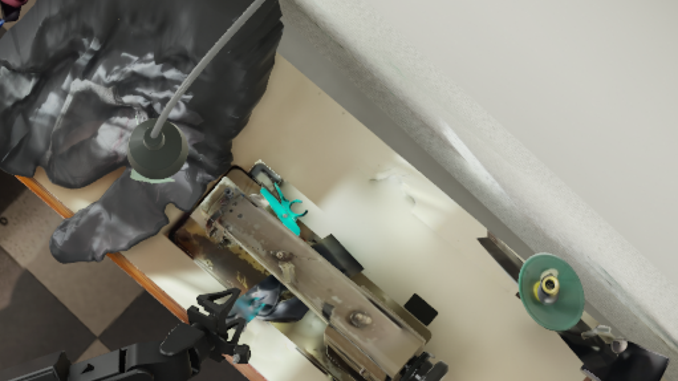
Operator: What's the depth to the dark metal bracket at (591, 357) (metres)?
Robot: Its depth is about 4.50 meters.
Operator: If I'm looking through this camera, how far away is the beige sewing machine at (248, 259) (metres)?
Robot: Roughly 4.60 meters.
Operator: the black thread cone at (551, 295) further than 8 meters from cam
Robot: no
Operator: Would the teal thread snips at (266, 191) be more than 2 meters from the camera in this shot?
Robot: yes
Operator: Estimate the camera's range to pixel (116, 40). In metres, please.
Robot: It's 4.58 meters away.
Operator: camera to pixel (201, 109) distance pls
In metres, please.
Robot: About 4.56 meters from the camera.
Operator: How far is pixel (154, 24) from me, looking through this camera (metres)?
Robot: Somewhere near 4.58 meters.
